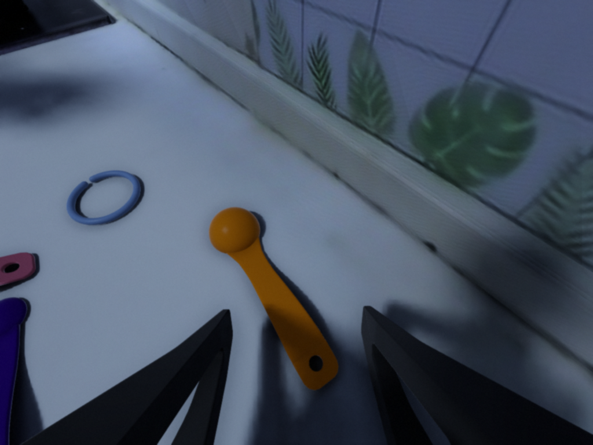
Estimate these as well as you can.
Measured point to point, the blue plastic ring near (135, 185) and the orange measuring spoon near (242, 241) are 90 mm apart.
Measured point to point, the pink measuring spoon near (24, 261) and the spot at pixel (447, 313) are 232 mm apart.
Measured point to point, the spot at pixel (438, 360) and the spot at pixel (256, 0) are 218 mm apart.
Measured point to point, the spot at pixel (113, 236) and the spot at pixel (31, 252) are 45 mm apart.
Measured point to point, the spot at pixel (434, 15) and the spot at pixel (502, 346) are 151 mm apart.
